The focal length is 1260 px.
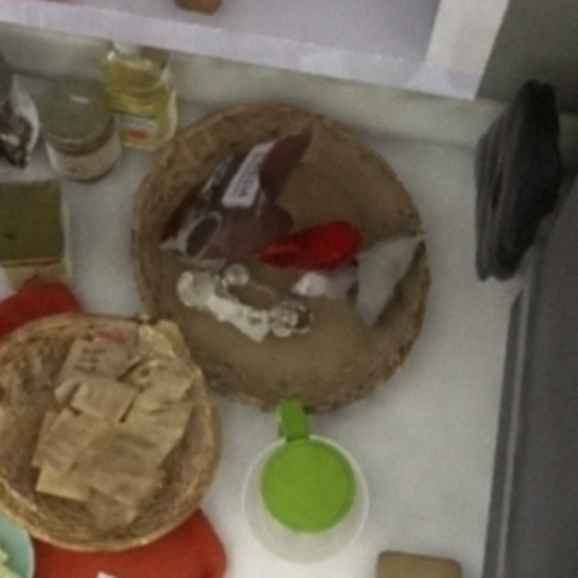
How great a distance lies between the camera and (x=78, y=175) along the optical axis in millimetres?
1315

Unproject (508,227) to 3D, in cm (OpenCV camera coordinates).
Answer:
(19.9, -5.7, 115.7)

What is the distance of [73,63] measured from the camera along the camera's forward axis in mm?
1334

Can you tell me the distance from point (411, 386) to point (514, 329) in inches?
4.58

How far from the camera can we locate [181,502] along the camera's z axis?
46.17 inches

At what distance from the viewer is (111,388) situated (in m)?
1.202

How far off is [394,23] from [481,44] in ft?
0.239

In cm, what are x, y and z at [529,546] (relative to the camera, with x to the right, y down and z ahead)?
(18.5, 19.8, 99.9)

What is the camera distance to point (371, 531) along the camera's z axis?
123.2cm

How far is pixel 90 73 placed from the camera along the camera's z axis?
134.8cm

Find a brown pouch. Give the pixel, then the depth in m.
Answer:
[248,210], 1.205 m

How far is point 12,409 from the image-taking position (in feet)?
3.981

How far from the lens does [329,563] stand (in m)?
1.221
